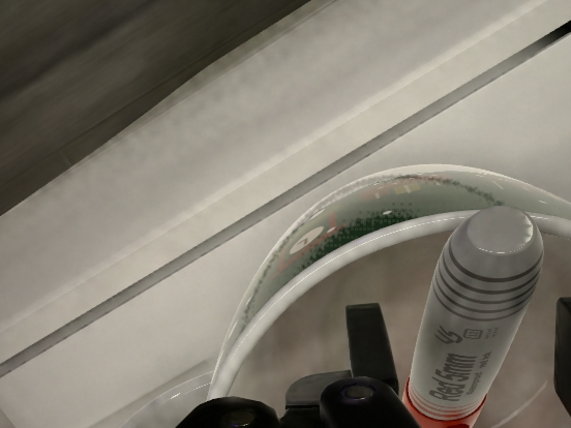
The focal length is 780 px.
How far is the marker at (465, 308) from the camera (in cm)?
16.2
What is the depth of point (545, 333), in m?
0.245
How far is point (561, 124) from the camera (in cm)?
24.0
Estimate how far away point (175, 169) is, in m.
0.258
